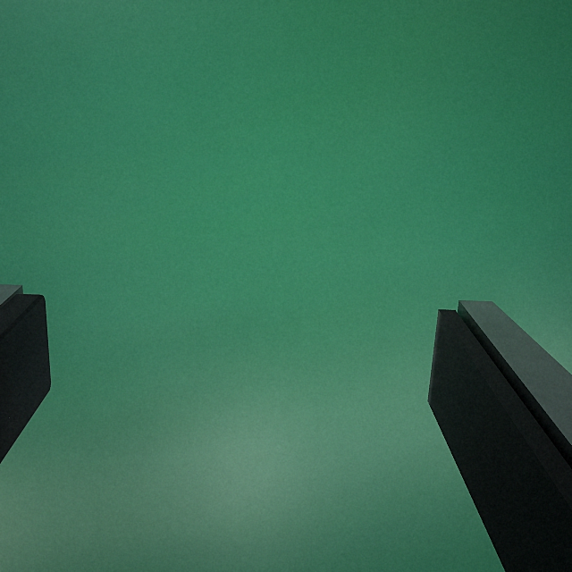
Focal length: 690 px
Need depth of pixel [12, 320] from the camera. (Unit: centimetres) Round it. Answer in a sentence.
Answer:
I'd say 7 centimetres.
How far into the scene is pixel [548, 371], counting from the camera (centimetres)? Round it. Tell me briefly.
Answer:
Maybe 6 centimetres.
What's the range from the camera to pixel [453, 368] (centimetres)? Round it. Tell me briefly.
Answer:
7 centimetres from the camera.
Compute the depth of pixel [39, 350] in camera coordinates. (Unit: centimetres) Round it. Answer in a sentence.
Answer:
I'd estimate 8 centimetres.
